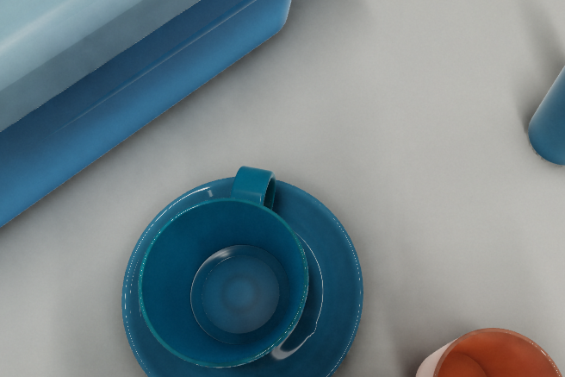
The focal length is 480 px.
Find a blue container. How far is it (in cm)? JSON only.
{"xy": [257, 286], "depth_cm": 20.1}
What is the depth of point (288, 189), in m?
0.210
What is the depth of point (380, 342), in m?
0.200
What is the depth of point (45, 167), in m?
0.197
